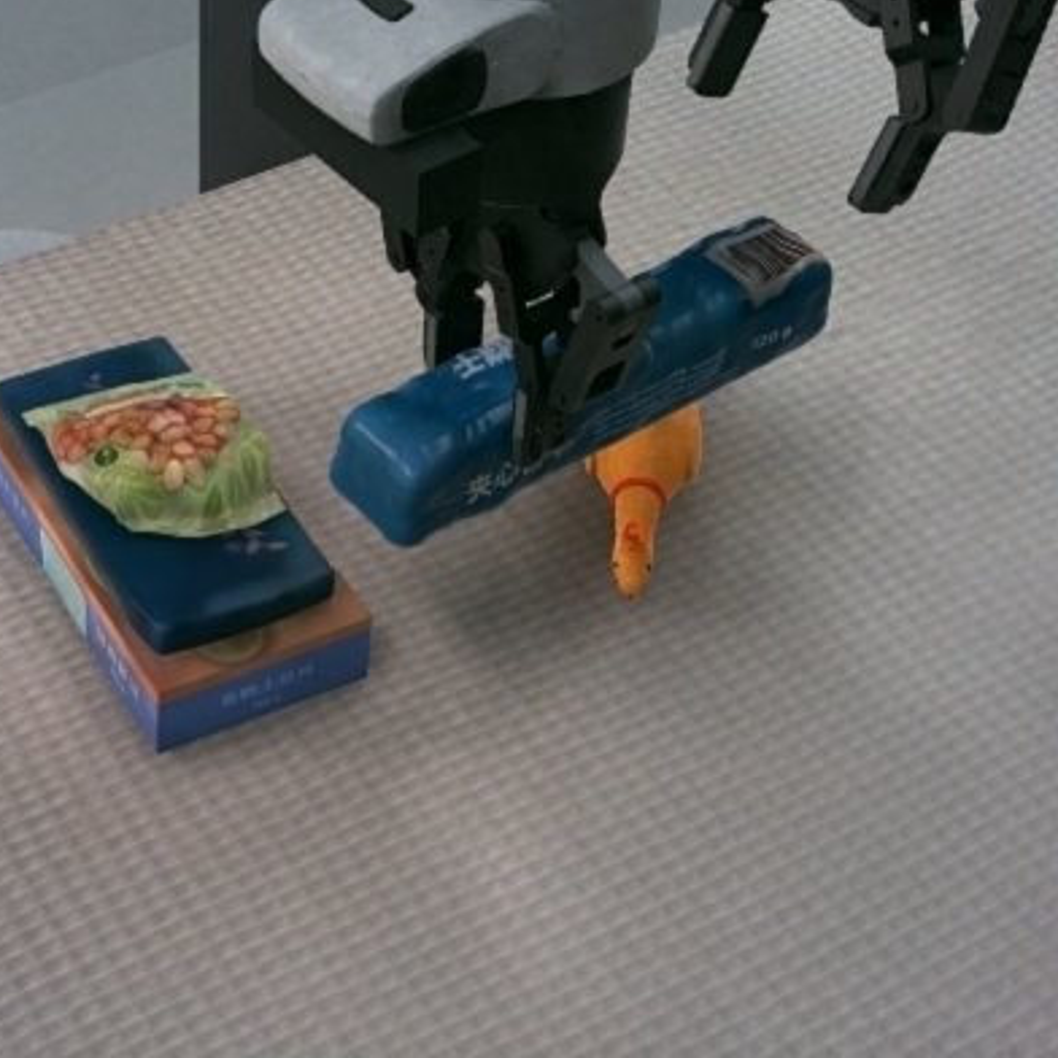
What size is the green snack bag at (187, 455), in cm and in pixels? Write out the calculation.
Physical size ≈ 7.8 cm
Endpoints: (78, 483), (264, 436)
Size in pixels = sqrt((264 - 78)^2 + (483 - 436)^2) = 192 px
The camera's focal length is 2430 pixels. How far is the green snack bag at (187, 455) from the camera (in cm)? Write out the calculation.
Distance = focal length * physical size / size in pixels = 2430 * 7.8 / 192 = 98.7 cm
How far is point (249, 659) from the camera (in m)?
0.953
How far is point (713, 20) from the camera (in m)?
0.954
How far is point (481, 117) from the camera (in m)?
0.783
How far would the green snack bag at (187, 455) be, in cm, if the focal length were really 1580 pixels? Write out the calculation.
Distance = focal length * physical size / size in pixels = 1580 * 7.8 / 192 = 64.2 cm
